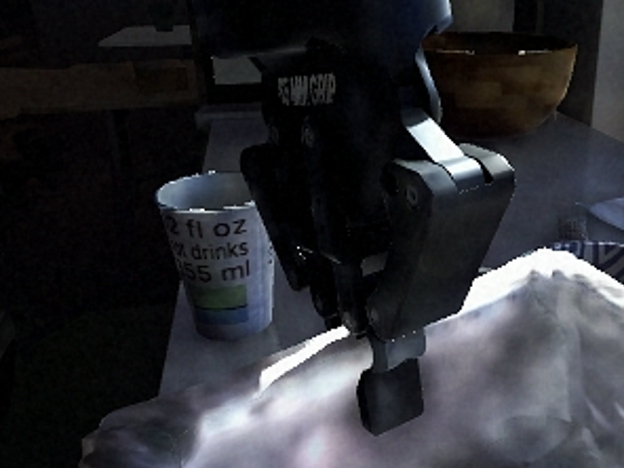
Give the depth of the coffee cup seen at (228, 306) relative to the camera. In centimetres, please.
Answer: The camera is separated from the coffee cup seen at (228, 306) by 51cm.
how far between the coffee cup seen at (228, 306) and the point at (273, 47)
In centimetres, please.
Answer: A string stretched from the coffee cup seen at (228, 306) to the point at (273, 47) would measure 36cm.
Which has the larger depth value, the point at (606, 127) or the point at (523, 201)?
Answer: Looking at the point at (606, 127) and the point at (523, 201), the one further back is the point at (606, 127).
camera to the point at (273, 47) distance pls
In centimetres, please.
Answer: The camera sees the point at (273, 47) at a depth of 17cm.
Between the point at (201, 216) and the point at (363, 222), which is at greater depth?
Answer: For the point at (201, 216) versus the point at (363, 222), the deeper object is the point at (201, 216).
